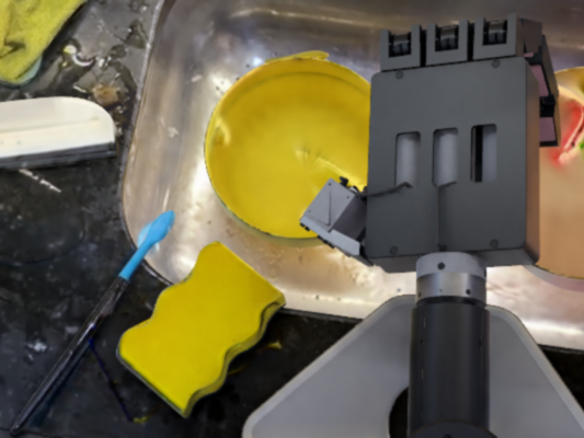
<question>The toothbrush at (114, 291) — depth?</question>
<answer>1019 millimeters</answer>
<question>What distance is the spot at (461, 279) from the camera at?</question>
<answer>894 millimeters</answer>
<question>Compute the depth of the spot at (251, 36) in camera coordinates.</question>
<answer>1243 millimeters</answer>
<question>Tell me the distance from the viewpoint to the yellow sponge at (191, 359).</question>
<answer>981 millimeters</answer>
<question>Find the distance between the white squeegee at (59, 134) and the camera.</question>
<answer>1059 millimeters</answer>
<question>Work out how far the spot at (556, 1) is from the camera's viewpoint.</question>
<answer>1138 millimeters</answer>
